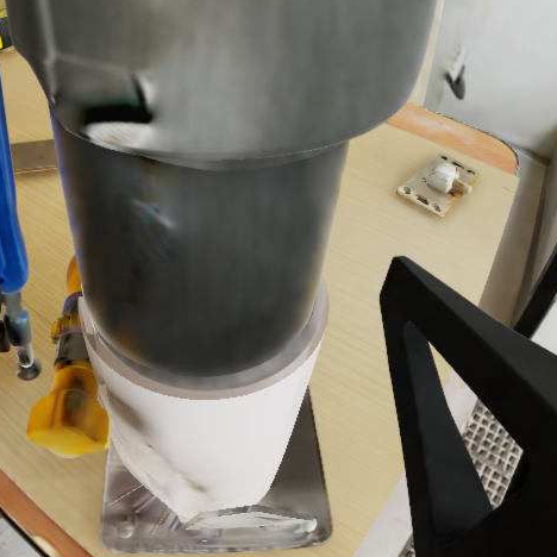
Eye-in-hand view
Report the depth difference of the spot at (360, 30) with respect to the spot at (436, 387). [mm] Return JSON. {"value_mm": -47}
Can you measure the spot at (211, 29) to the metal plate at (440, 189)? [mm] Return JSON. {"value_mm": 342}
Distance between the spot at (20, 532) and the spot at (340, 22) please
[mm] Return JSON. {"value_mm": 235}
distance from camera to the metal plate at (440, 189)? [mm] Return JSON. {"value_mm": 372}
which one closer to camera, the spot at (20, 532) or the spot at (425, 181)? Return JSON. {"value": "spot at (20, 532)"}
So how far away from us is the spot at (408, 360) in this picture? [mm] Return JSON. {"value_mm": 111}
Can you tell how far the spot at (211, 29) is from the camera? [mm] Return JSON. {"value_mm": 57}
